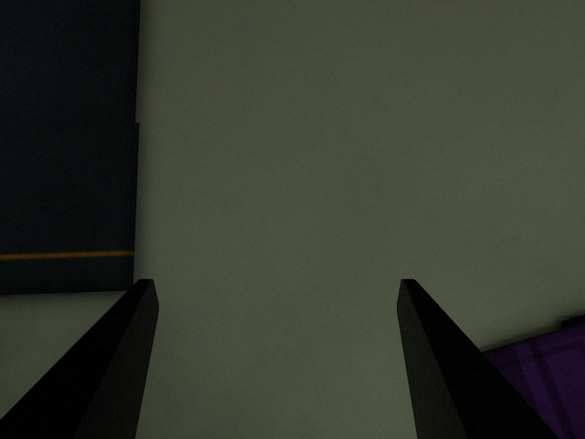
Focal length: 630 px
point (84, 72) camera distance	30.5cm
point (343, 127) camera depth	31.1cm
point (20, 8) distance from point (343, 297)	21.5cm
